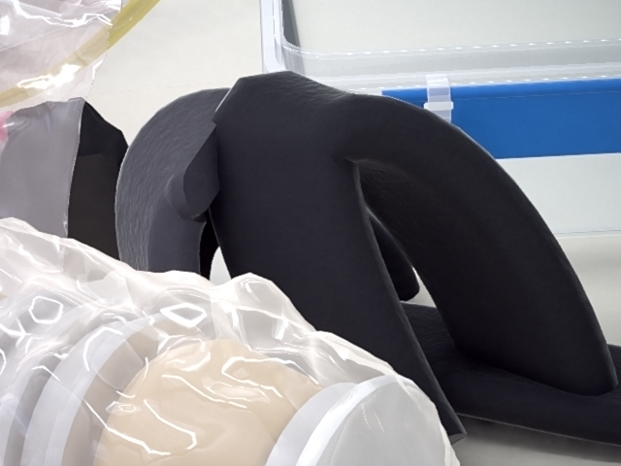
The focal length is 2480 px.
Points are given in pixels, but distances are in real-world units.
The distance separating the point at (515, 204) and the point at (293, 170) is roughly 0.053 m.
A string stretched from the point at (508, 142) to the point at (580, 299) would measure 0.075 m.
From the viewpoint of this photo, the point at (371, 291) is 0.561 m away.
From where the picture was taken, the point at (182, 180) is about 0.561 m away.
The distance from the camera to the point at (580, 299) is 0.582 m.
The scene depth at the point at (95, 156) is 0.642 m.
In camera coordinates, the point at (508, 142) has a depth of 0.645 m.
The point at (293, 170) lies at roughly 0.562 m from the camera.
